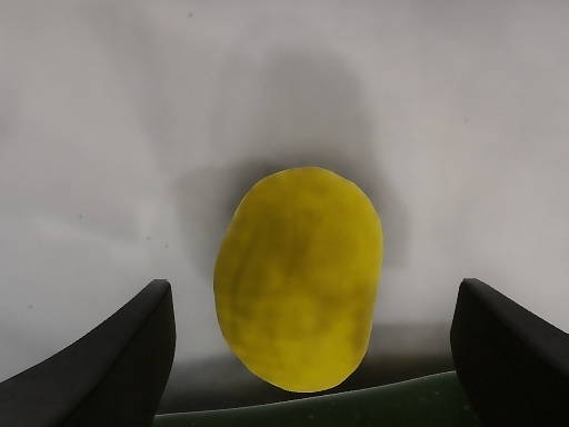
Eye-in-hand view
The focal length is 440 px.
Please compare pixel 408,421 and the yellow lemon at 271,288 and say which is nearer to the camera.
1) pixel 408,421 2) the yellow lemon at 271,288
2
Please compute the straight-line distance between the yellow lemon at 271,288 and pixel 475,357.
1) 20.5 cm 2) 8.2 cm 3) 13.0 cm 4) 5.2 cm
4
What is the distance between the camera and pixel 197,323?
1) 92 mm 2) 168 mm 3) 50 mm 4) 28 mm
2
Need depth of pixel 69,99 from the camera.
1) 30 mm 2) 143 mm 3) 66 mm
2
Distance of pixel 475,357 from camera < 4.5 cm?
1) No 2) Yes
1
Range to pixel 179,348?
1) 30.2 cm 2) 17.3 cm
2
